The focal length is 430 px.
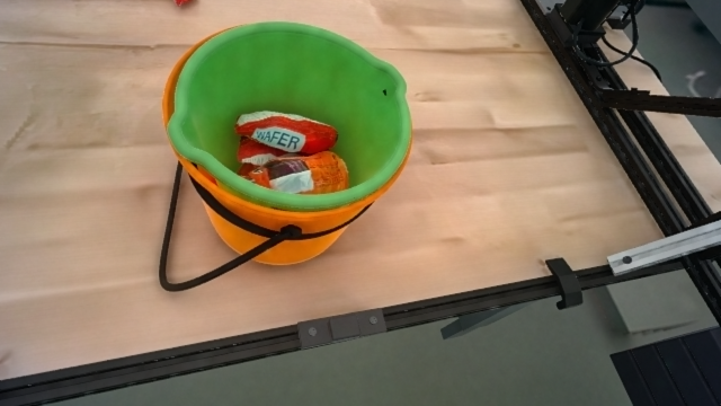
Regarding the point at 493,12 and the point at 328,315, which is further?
the point at 493,12

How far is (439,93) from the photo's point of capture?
557 millimetres

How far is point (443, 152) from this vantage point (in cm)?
50.8

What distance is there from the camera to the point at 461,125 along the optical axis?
0.54 meters

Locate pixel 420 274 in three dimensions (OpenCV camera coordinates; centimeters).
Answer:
(5.9, 7.0, 42.3)

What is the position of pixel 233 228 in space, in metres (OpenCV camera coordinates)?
(-0.095, 0.019, 0.321)

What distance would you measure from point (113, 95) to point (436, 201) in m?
0.35

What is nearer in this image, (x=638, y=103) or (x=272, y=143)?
(x=272, y=143)

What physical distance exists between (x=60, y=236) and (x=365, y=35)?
1.378 feet

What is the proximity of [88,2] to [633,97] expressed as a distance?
66.6 centimetres

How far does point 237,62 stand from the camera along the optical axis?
334 mm

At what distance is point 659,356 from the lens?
1.777 feet

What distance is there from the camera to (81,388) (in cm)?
31.1

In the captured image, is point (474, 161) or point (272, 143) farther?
point (474, 161)

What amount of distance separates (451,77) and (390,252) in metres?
0.28

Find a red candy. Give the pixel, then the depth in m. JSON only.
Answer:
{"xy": [296, 137], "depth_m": 0.364}

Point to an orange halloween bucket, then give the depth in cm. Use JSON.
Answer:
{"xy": [269, 250], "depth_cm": 34.6}

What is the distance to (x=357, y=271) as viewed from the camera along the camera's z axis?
0.41 meters

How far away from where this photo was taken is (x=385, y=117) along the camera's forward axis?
13.45 inches
